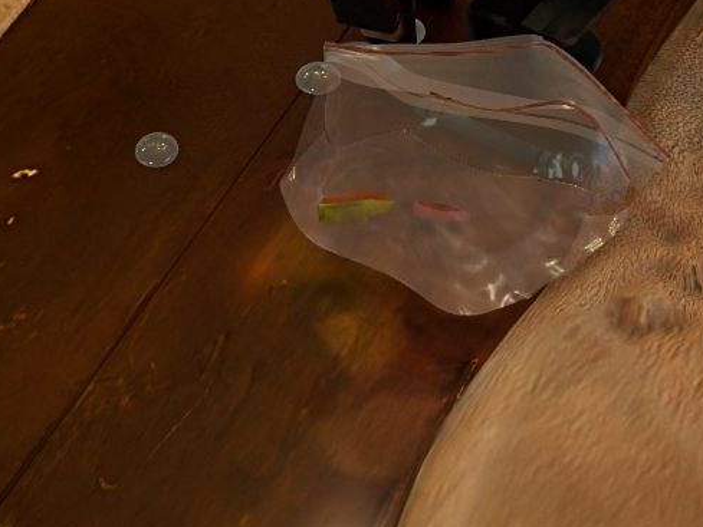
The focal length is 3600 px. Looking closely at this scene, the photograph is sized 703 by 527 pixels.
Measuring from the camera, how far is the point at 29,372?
1512 millimetres

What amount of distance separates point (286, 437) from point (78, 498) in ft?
0.293

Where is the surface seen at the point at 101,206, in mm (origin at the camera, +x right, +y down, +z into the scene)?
(-110, -25, 1587)

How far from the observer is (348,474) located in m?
1.458

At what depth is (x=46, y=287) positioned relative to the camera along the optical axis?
1550mm

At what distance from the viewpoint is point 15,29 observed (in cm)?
168.1

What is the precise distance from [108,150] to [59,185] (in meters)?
0.031

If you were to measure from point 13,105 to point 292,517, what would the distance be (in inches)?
11.55

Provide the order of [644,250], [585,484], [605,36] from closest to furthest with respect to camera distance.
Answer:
[585,484] → [644,250] → [605,36]

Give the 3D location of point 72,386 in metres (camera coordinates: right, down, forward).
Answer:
(-0.116, 0.052, 1.505)

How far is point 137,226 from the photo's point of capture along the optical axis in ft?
5.169

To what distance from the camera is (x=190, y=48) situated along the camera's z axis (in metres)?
1.663

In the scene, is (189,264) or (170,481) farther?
(189,264)

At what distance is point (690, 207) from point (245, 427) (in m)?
0.222

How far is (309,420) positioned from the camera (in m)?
1.482

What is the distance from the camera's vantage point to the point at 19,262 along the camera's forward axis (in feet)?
5.128

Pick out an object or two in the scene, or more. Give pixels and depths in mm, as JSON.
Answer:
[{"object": "clear plastic bag", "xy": [538, 134], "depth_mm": 1533}]

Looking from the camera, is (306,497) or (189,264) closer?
(306,497)
